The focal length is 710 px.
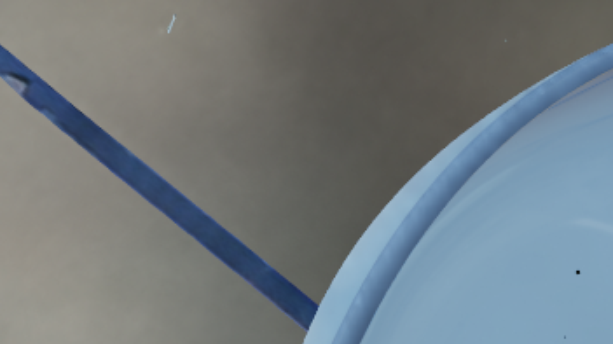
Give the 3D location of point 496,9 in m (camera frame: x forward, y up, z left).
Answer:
(0.273, 0.063, -0.073)

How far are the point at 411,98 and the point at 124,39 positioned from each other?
0.367 ft

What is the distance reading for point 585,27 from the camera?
0.899ft

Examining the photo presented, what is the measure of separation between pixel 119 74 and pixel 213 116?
0.040 metres

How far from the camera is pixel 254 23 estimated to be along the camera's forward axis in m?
0.269

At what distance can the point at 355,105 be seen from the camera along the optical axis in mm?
271

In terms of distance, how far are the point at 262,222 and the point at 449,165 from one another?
0.198 metres

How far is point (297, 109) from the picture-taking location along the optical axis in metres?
0.270

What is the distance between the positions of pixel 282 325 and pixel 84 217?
84mm

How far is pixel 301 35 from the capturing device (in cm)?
27.0

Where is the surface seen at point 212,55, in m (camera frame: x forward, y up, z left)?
(0.268, 0.045, 0.036)

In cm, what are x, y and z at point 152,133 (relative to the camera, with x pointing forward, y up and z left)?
(26.8, 1.5, 5.8)

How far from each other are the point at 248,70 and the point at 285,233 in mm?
63

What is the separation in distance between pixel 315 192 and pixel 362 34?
63mm

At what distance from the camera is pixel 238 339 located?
27.1 centimetres

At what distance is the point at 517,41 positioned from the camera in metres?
0.273

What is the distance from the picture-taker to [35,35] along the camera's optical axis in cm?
26.5

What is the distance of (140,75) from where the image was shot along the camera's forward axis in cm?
26.7
